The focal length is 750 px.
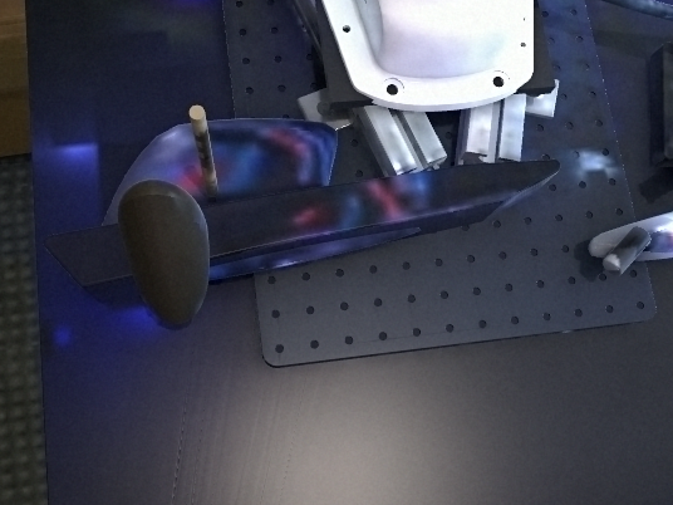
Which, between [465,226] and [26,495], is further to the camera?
[26,495]

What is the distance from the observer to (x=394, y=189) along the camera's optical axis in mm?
524

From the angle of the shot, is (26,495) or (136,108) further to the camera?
(26,495)

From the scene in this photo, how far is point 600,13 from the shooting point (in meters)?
0.654

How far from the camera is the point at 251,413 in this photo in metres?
0.542

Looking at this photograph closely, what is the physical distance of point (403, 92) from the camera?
1.774 ft

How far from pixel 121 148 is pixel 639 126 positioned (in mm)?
427

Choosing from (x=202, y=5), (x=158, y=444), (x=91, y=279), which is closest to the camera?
(x=91, y=279)

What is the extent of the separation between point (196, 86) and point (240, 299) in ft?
0.584

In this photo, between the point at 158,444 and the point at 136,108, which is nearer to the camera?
the point at 158,444

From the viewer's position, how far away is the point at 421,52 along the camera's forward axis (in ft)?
1.683

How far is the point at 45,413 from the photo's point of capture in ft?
1.738

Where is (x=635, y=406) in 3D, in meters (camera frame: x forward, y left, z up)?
(0.567, -0.230, -0.118)

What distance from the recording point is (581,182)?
1.968ft

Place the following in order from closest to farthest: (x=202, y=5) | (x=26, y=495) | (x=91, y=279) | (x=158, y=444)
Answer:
1. (x=91, y=279)
2. (x=158, y=444)
3. (x=202, y=5)
4. (x=26, y=495)

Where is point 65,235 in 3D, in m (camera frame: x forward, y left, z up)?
(0.494, 0.177, 0.011)

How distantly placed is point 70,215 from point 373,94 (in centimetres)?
24.4

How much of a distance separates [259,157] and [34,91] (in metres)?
0.198

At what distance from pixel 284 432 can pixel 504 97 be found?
29.4 cm

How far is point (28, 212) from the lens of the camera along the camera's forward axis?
1298 mm

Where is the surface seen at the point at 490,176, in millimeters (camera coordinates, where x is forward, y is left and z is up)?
(533, -110, 54)

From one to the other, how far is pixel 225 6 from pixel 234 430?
1.096ft

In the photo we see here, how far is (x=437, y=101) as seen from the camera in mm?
539
